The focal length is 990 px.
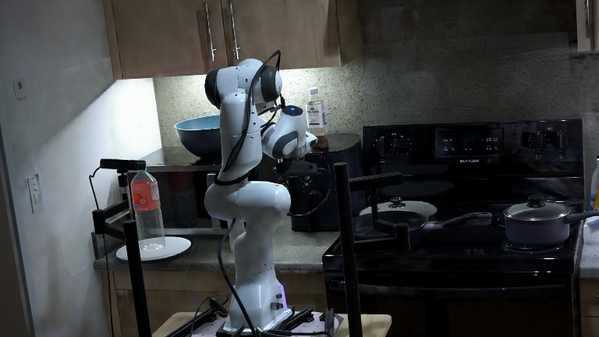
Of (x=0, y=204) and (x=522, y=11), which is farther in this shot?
(x=522, y=11)

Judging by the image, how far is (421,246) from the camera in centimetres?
306.0

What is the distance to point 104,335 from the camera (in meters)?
3.495

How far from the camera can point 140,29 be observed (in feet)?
11.502

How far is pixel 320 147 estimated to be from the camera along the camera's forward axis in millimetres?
3449

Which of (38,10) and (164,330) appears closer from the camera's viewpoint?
(164,330)

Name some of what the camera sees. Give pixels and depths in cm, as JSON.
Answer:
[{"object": "dark pot", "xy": [532, 232], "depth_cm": 289.8}, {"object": "large clear bottle", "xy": [151, 241], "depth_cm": 339.4}, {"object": "black pan", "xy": [421, 221], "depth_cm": 313.0}]

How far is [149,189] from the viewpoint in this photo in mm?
3354

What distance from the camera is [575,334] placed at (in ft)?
9.502

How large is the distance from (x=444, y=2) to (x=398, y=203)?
719 millimetres

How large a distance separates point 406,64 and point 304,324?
3.729ft

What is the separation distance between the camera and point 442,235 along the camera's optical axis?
3152mm

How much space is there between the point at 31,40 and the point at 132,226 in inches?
31.71

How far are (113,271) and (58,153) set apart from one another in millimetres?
484

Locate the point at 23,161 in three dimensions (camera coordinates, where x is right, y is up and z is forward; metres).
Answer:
(-0.856, 0.023, 3.061)

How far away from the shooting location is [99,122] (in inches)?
137.40

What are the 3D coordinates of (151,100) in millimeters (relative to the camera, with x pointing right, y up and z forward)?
(-577, 266, 3859)

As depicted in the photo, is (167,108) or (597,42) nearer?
(597,42)
